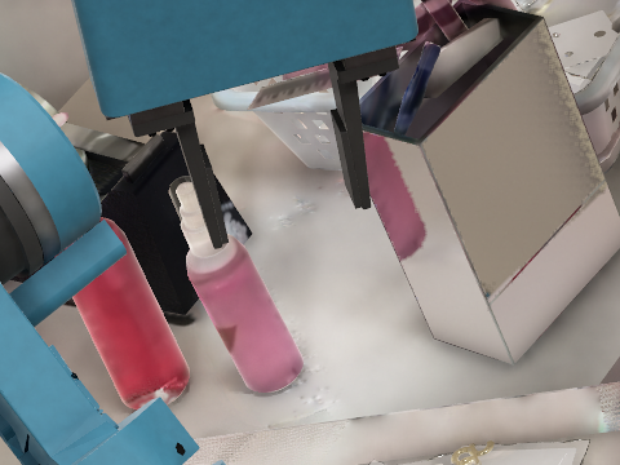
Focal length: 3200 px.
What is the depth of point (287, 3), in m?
1.364
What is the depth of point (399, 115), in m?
1.546
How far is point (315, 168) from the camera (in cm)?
181.0
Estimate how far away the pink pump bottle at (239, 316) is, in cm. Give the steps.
Actual size ≈ 3.3 cm
Edge pixels: (217, 329), (273, 299)
Size in the image = √((273 − 217)² + (329 − 299)²) = 64 px
Depth = focal length × actual size ÷ size in the image = 3200 × 3.3 ÷ 64 = 165.0 cm
